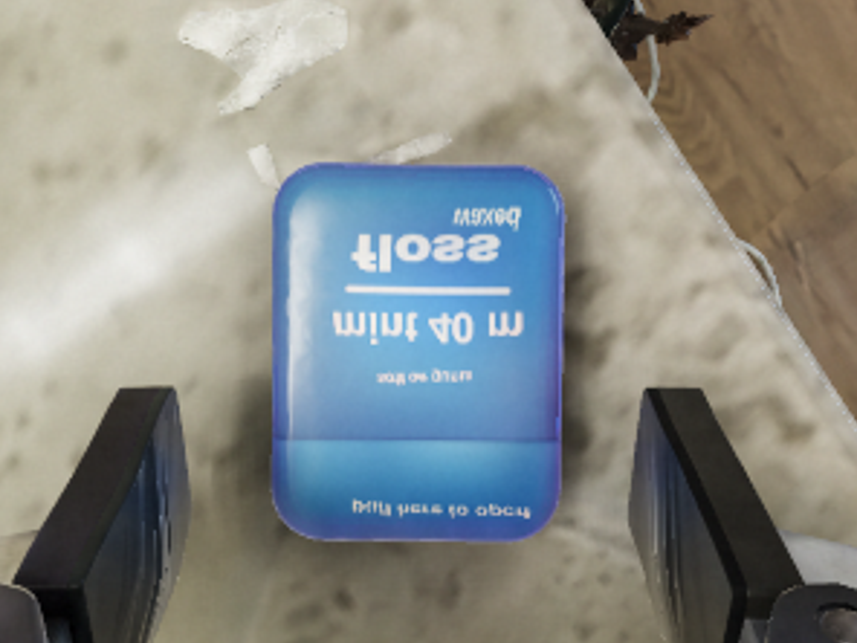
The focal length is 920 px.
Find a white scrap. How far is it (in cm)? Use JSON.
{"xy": [299, 21], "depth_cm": 13.6}
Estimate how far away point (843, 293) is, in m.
0.993
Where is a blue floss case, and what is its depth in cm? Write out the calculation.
Location: (438, 267)
Endpoints: (418, 165), (418, 541)
Size in the image = 541 - 165 = 376 px
Physical size: about 5.0 cm
Distance = focal length * physical size / size in the image = 920 * 5.0 / 376 = 12.2 cm
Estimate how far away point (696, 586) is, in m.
0.094
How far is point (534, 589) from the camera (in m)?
0.142
